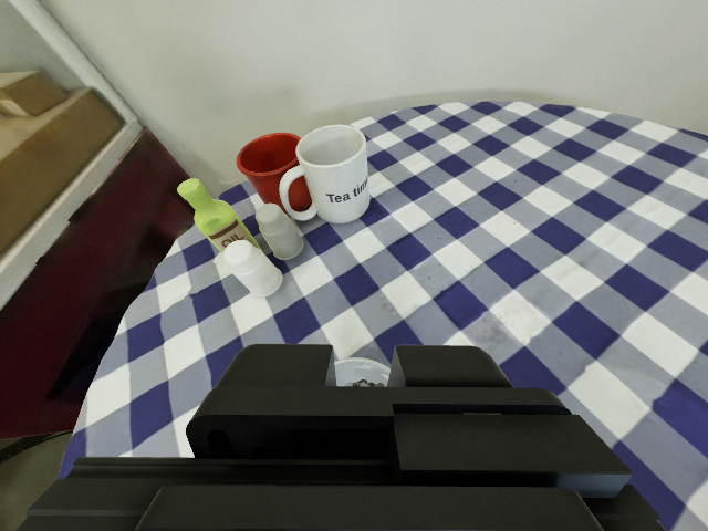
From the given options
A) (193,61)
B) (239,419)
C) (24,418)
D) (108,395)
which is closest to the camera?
(239,419)

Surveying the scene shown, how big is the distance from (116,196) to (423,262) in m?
0.694

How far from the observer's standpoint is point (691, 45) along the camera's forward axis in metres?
0.498

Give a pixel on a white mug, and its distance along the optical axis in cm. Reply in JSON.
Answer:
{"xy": [323, 153], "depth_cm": 31.8}

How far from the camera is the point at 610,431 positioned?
18.8cm

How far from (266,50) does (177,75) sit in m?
0.222

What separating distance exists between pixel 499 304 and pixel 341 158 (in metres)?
0.273

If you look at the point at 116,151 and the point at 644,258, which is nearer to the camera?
the point at 644,258

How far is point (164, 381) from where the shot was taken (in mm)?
247

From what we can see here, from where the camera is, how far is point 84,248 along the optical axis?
466 millimetres

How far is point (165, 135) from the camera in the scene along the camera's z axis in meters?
0.648

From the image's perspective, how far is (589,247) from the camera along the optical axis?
27.3 cm

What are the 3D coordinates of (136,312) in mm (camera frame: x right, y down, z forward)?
(-274, 59, 292)

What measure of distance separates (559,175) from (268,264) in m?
0.422

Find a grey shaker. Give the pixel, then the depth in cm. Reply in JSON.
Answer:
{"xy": [267, 216], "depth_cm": 25.7}

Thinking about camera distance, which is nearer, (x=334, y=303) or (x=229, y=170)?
(x=334, y=303)

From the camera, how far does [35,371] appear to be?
389mm

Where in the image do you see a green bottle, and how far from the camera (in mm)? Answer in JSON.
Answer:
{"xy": [225, 220], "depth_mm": 246}

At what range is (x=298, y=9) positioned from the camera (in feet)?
1.461

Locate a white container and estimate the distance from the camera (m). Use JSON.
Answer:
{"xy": [259, 281], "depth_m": 0.259}

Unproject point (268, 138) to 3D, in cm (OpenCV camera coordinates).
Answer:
(-12.2, -18.0, 32.9)
